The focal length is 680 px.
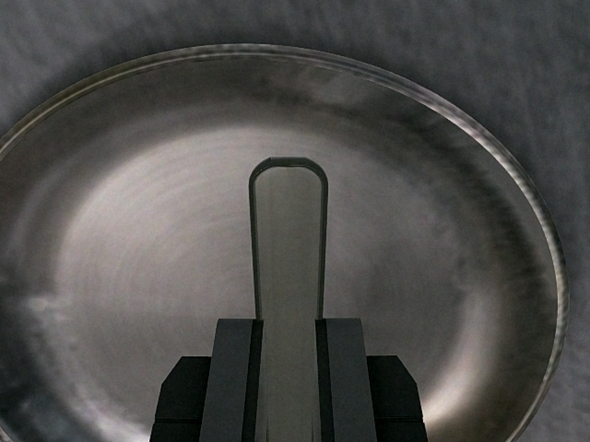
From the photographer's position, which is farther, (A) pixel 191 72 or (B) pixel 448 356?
(B) pixel 448 356

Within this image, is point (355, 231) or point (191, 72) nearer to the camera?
point (191, 72)

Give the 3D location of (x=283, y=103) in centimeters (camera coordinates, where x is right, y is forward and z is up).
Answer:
(-0.2, 13.7, 2.4)

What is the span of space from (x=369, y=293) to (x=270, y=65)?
0.208ft

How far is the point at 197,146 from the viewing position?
14.3 centimetres

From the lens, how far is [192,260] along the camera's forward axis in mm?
158

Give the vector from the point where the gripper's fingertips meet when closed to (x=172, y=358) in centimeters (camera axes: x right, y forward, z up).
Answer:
(-3.0, 7.3, -0.9)

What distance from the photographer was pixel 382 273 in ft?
0.523

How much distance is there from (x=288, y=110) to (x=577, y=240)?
0.073 metres

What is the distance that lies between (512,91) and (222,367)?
0.280ft

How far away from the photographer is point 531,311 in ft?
0.507

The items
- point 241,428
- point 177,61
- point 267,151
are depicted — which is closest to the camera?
point 241,428

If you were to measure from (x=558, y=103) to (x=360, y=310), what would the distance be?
0.065 meters

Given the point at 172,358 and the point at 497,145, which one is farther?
the point at 172,358

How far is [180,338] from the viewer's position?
17.0cm

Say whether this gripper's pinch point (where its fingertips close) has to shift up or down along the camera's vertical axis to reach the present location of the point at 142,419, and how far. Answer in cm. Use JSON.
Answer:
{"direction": "down", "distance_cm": 2.8}

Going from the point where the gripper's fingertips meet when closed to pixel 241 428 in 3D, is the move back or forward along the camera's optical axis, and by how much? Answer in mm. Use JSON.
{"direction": "back", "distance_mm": 18}

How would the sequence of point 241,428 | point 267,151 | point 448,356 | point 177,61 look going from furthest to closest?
point 448,356
point 267,151
point 177,61
point 241,428

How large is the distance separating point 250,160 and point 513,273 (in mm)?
64

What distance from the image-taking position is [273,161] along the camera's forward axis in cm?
8.3

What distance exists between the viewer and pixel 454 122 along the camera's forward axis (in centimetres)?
12.6

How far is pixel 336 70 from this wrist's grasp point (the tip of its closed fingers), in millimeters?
57

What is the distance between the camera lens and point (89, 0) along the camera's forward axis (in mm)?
130

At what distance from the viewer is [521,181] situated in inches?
5.17

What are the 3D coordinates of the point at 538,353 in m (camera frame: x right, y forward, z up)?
(0.056, 0.157, -0.030)

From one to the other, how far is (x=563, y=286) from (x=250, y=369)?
0.083 m

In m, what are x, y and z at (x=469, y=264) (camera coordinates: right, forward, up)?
(0.040, 0.157, -0.010)
